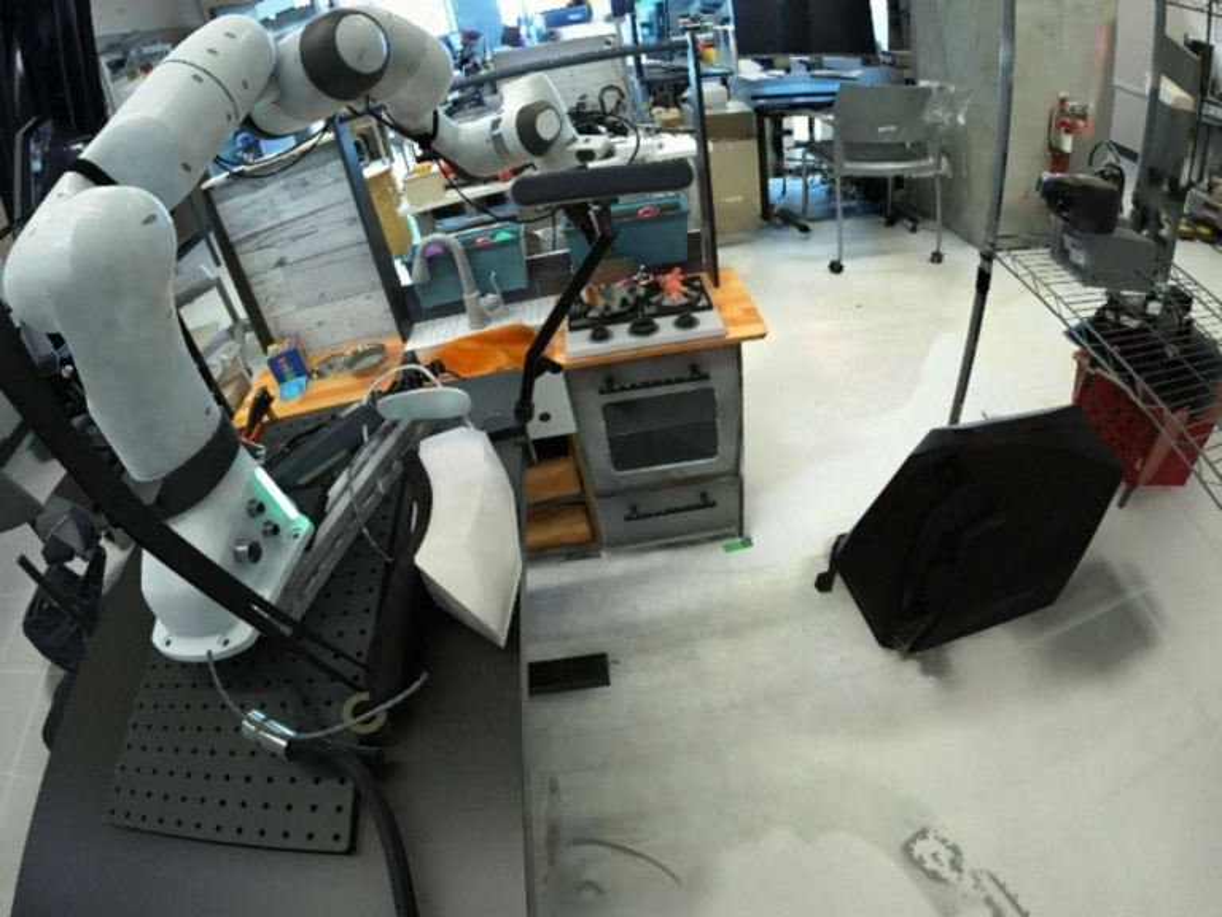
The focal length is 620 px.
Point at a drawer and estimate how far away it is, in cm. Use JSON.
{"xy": [659, 519], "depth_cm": 141.5}
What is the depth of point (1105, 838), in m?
0.756
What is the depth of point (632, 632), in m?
1.329
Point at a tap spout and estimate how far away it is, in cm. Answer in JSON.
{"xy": [468, 280], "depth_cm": 119.2}
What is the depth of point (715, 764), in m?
1.074
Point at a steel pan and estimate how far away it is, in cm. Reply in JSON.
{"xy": [363, 362], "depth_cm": 123.8}
